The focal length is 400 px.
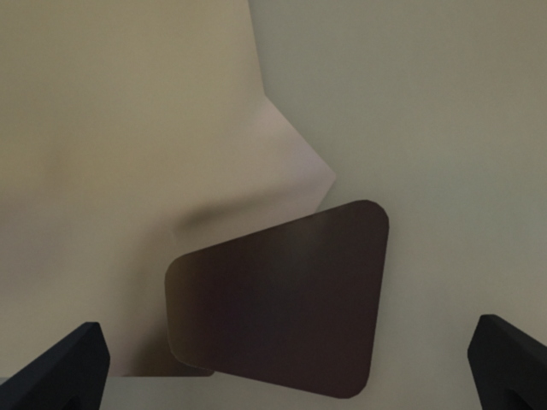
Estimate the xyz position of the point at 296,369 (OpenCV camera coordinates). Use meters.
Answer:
(0.007, 0.047, 0.115)

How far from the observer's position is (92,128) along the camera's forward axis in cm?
14.5

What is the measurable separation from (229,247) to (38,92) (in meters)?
0.096

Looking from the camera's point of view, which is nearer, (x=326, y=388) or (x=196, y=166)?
(x=326, y=388)

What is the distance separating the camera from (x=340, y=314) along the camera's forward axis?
0.120 meters

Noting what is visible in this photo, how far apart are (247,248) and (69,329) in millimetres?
60

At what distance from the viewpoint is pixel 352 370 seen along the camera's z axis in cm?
11.5

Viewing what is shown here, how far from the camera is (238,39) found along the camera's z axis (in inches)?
6.20

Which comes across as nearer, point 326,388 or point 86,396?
point 86,396

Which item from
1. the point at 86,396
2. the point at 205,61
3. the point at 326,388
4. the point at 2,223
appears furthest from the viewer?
the point at 205,61

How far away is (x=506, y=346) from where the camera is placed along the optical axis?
0.080m

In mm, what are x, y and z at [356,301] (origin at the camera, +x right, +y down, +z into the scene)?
(25, 29, 121)

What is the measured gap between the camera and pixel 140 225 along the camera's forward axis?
13.4 centimetres

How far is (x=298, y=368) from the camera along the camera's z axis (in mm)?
115

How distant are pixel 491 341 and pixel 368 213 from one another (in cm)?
5.3

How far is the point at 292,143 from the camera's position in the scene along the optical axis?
5.64 inches
